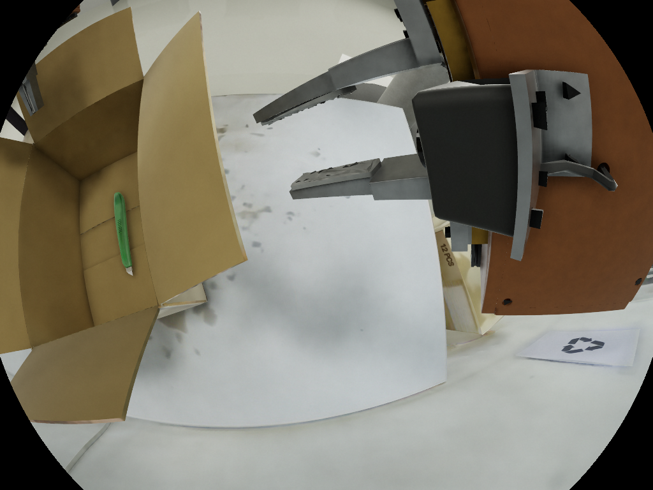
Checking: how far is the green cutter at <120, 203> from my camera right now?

0.285 meters

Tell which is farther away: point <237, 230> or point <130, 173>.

Point <130, 173>

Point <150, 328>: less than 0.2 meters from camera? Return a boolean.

True

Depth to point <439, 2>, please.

0.030 meters

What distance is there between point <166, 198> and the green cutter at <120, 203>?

0.262 meters

